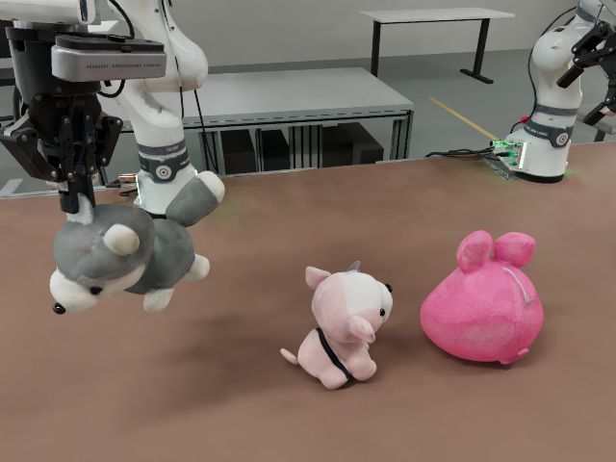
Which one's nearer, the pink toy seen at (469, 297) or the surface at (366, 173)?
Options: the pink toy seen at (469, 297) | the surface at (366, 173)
the pink toy seen at (469, 297)
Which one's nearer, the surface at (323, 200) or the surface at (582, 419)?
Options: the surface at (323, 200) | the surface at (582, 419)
the surface at (582, 419)
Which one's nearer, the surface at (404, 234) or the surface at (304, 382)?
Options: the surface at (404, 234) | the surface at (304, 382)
the surface at (304, 382)
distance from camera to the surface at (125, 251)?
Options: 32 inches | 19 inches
19 inches
